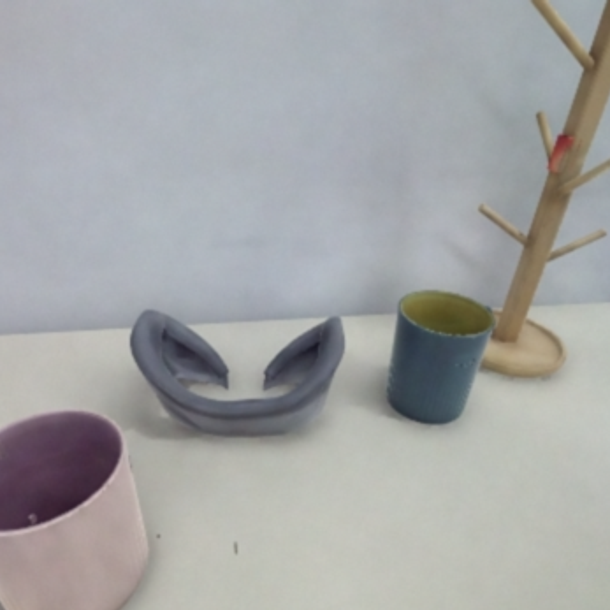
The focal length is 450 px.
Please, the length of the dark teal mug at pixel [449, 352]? Along its longest axis, the dark teal mug at pixel [449, 352] measures 122 millimeters.
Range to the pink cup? The camera is separated from the pink cup by 199 millimeters.
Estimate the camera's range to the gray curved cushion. From the viewpoint of this photo, the gray curved cushion is 353 millimeters away.
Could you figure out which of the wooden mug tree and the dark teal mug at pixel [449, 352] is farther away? Of the wooden mug tree and the dark teal mug at pixel [449, 352], the one farther from the camera is the wooden mug tree.
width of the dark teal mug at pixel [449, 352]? The width of the dark teal mug at pixel [449, 352] is 76 millimeters.
